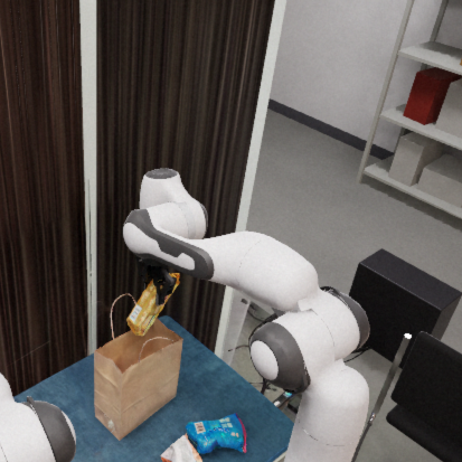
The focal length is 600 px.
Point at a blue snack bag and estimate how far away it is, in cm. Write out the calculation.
Position in the image: (223, 431)
Endpoints: (193, 442), (246, 431)
Span in the image = √((246 − 193)² + (442 − 431)²) = 54 px
Physical span ≈ 15.5 cm
Distance from the camera = focal length × physical span ÷ span in the image = 600 × 15.5 ÷ 54 = 172.2 cm
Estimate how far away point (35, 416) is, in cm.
89.2
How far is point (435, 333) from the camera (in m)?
2.748
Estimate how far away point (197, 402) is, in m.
1.737
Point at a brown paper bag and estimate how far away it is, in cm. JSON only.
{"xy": [124, 387], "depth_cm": 151.2}
